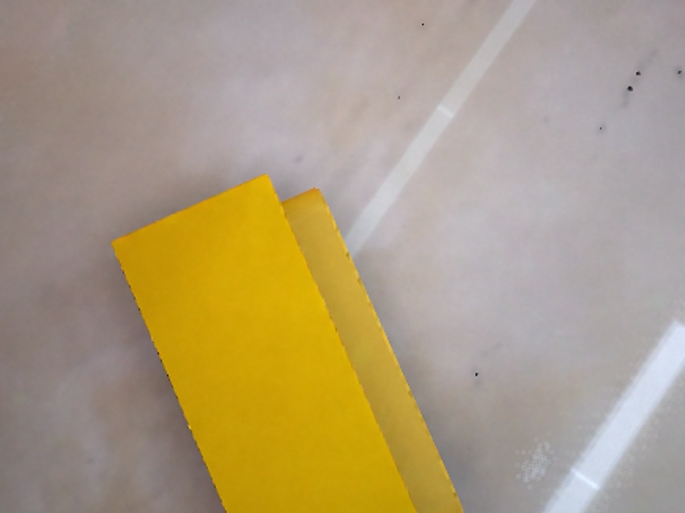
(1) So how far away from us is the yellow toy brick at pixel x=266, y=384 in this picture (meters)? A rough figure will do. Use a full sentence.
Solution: The range from the camera to the yellow toy brick at pixel x=266, y=384 is 0.07 meters.
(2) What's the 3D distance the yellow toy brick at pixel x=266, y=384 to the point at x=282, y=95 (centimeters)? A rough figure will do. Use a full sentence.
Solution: distance from the yellow toy brick at pixel x=266, y=384 to the point at x=282, y=95 is roughly 5 centimeters
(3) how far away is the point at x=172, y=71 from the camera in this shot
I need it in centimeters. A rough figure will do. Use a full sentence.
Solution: The point at x=172, y=71 lies at roughly 11 centimeters from the camera.
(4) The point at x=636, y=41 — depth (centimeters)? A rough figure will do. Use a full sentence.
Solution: Along the camera's viewing axis, the point at x=636, y=41 is 11 centimeters out.
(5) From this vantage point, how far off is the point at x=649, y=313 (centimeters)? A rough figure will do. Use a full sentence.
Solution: From the viewpoint of this photo, the point at x=649, y=313 is 11 centimeters away.
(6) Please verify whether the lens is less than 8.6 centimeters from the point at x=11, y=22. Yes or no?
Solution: No
